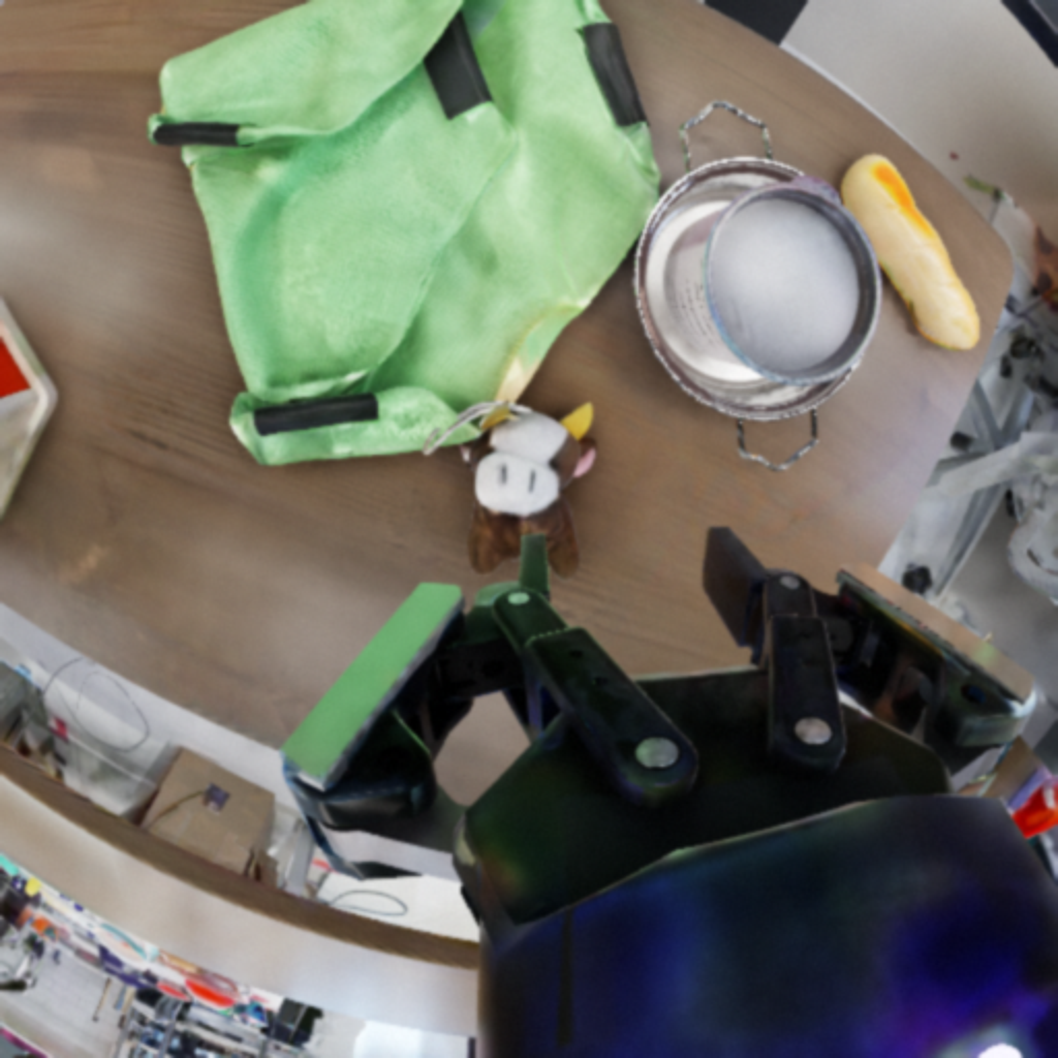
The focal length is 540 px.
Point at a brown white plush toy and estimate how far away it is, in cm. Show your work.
Pixel: (525, 443)
Opposite edges: (507, 559), (511, 403)
Apparent size = √((511 − 507)² + (559 − 403)²) = 156 px
Physical size ≈ 6.0 cm
Distance = focal length × physical size ÷ apparent size = 540 × 6.0 ÷ 156 = 20.8 cm
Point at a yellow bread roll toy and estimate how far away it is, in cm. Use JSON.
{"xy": [922, 267], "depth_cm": 16.5}
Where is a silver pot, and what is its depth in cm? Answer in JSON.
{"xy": [674, 211], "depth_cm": 18.0}
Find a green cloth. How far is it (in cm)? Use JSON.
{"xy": [364, 327], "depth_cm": 19.3}
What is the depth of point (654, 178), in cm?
16.9
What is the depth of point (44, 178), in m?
0.150
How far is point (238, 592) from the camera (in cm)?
24.3
